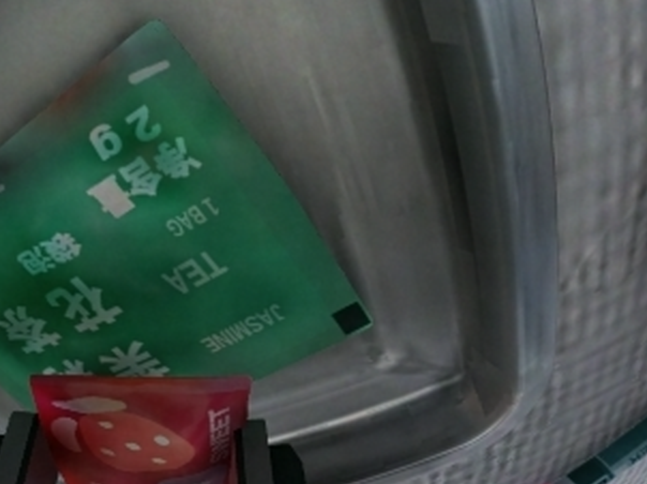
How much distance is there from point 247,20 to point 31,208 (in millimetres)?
58

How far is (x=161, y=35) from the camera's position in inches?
3.43

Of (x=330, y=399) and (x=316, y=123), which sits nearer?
(x=316, y=123)

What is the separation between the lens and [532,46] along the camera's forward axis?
90 mm

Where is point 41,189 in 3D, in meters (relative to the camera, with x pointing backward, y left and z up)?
(-0.097, 0.056, 0.010)

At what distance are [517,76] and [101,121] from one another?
0.257 feet

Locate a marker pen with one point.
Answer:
(605, 465)

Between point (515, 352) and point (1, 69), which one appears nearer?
point (1, 69)

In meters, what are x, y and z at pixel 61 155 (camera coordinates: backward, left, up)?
(-0.095, 0.050, 0.016)

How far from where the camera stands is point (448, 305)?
0.484 feet

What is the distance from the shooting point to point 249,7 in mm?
93

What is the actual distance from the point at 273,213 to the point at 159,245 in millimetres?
25

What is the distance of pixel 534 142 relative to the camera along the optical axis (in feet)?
0.333

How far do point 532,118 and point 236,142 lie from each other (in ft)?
0.190

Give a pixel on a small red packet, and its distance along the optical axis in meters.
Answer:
(121, 444), 0.095 meters

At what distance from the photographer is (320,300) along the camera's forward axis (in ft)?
0.427

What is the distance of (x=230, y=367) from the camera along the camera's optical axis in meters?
0.138

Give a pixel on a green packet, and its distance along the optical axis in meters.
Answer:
(183,268), 0.113 meters

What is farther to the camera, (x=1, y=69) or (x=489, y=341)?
(x=489, y=341)

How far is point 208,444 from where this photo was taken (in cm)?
10.1
